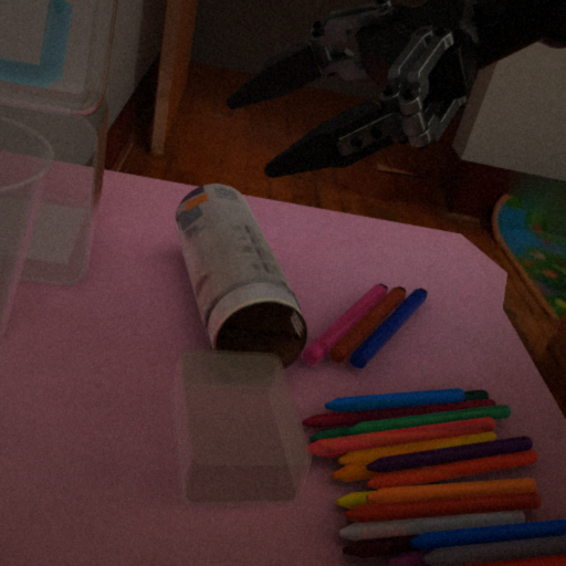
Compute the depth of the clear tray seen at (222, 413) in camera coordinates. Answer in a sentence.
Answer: The clear tray seen at (222, 413) appears at a camera distance of 34.7 cm.
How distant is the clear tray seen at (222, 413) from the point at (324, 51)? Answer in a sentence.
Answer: The clear tray seen at (222, 413) lies at a distance from the point at (324, 51) of about 22.1 cm.
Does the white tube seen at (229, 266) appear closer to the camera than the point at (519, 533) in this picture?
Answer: No.
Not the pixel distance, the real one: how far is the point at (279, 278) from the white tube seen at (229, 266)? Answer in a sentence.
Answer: The segment joining the point at (279, 278) and the white tube seen at (229, 266) has a length of 3.2 cm.
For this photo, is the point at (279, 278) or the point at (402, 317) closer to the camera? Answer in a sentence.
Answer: Of the two, the point at (279, 278) and the point at (402, 317), the one nearest the camera is the point at (279, 278).
